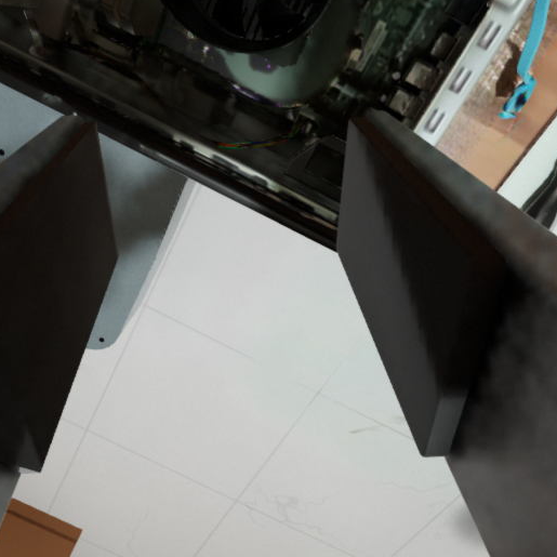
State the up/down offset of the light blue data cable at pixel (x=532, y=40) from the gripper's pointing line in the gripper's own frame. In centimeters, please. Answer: 0.5 centimetres up
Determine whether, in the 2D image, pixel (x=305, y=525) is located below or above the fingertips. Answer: below
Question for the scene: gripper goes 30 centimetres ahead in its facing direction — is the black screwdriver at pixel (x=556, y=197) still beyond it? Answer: no
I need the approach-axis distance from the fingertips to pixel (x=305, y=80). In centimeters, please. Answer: 25.1 centimetres
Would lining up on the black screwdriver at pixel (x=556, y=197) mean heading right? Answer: yes
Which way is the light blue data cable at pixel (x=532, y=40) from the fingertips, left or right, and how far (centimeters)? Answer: 16.7 centimetres right
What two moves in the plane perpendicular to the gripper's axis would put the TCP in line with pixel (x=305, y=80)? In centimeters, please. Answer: 5.5 centimetres right, 2.7 centimetres down
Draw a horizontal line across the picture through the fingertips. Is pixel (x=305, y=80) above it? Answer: yes
